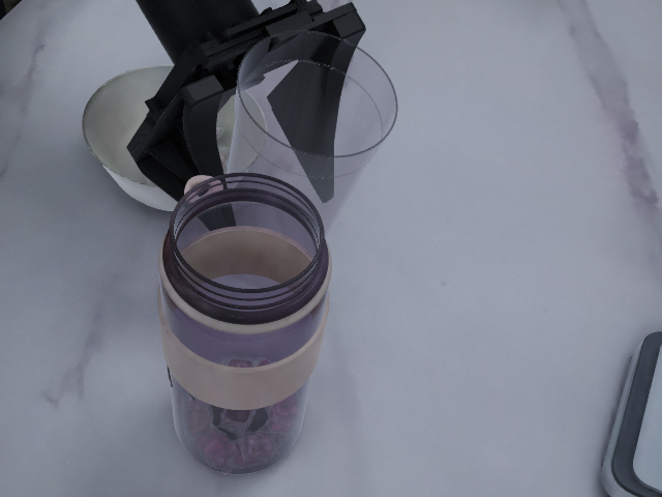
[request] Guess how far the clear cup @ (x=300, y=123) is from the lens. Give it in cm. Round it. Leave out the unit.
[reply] 54
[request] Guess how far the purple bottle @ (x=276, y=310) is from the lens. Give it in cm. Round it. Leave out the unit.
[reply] 39
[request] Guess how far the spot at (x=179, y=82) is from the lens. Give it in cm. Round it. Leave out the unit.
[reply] 50
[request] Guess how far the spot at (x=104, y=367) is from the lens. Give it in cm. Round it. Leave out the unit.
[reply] 57
